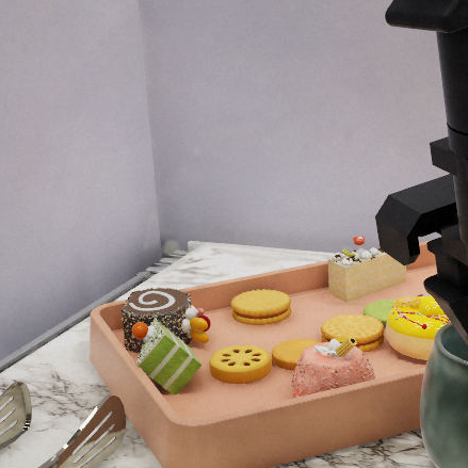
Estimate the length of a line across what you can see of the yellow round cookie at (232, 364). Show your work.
Physical size ≈ 4.5 cm
Endpoints: (209, 364), (271, 364)
Apparent size = 271 - 209 = 62 px
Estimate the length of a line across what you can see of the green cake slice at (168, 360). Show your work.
Physical size ≈ 5.6 cm
Endpoints: (132, 330), (190, 379)
Apparent size = √((190 - 132)² + (379 - 330)²) = 76 px
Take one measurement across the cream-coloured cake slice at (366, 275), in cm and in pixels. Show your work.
Physical size ≈ 3.9 cm
Endpoints: (365, 250), (368, 295)
Apparent size = √((368 - 365)² + (295 - 250)²) = 45 px
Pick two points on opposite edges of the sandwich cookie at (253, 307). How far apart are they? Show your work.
Physical size ≈ 4.8 cm
Endpoints: (231, 307), (289, 307)
Apparent size = 289 - 231 = 58 px
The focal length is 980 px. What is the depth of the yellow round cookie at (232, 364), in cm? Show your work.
Depth = focal length · physical size / apparent size = 980 · 4.5 / 62 = 71.1 cm
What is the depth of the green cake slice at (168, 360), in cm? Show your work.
Depth = focal length · physical size / apparent size = 980 · 5.6 / 76 = 72.2 cm
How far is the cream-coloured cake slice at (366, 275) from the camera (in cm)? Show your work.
Depth = focal length · physical size / apparent size = 980 · 3.9 / 45 = 84.9 cm
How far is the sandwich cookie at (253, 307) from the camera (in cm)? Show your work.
Depth = focal length · physical size / apparent size = 980 · 4.8 / 58 = 81.1 cm
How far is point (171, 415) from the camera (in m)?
0.609
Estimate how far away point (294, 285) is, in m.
0.843
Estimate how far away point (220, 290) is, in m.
0.818
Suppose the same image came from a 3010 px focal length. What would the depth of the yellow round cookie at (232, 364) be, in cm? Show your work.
Depth = focal length · physical size / apparent size = 3010 · 4.5 / 62 = 218.5 cm
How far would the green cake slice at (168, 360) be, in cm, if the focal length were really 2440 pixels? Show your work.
Depth = focal length · physical size / apparent size = 2440 · 5.6 / 76 = 179.8 cm
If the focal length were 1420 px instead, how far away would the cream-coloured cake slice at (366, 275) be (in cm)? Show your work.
Depth = focal length · physical size / apparent size = 1420 · 3.9 / 45 = 123.1 cm
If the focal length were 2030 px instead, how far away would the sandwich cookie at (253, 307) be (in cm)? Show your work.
Depth = focal length · physical size / apparent size = 2030 · 4.8 / 58 = 168.0 cm
